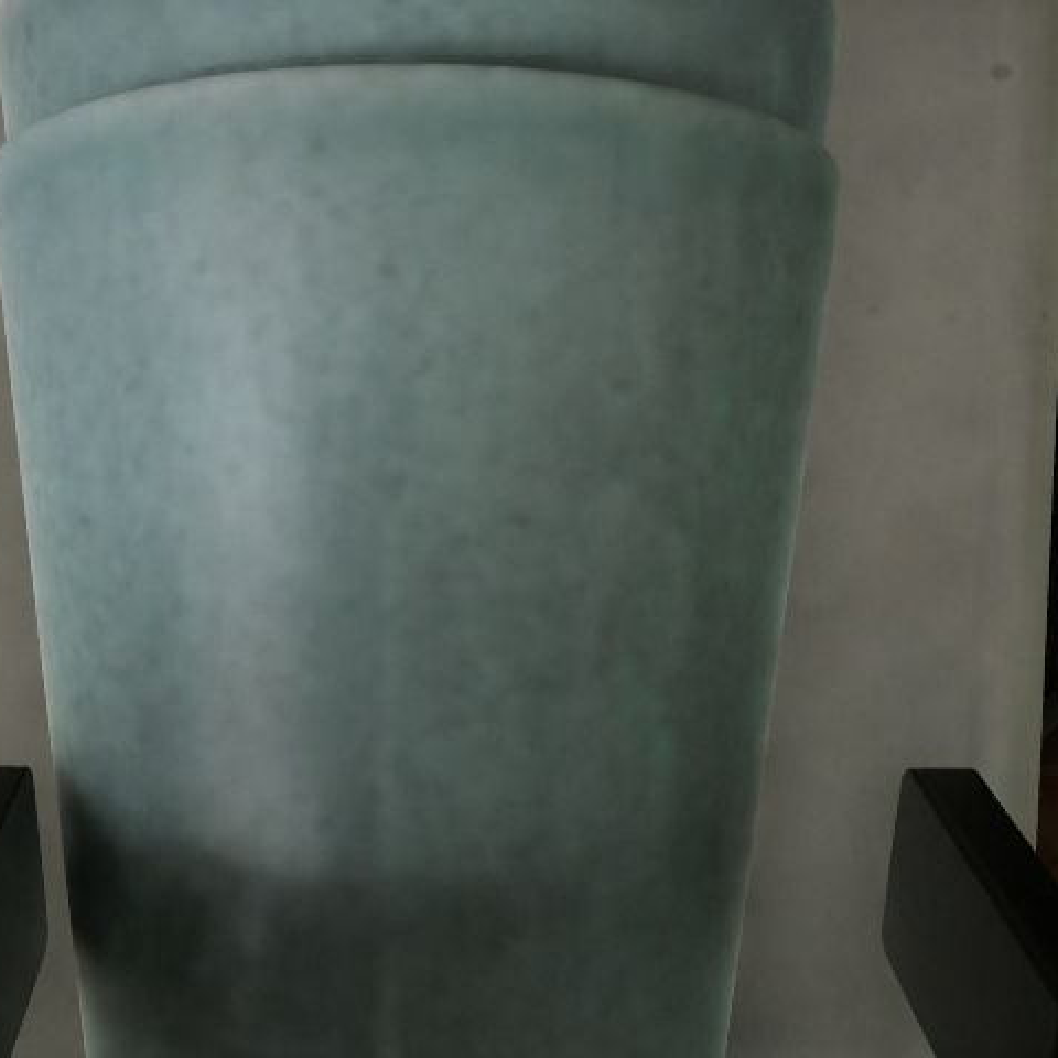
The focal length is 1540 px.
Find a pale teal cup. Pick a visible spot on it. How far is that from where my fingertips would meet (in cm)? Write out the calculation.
Where the fingertips would meet: at (458, 785), depth ≈ 16.6 cm
Pale teal cup: at (490, 468), depth ≈ 12.5 cm
Ahead = object depth - fingertip depth = 12.5 - 16.6 = -4.1 cm
Right of the fingertips ≈ 0.1 cm
Down from the fingertips ≈ -3.3 cm
Distance = √(ahead² + right² + down²) = √((-4.1)² + 0.1² + (-3.3)²) = 5.3 cm
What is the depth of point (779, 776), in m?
0.201
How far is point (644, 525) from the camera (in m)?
0.130
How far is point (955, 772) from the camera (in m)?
0.147
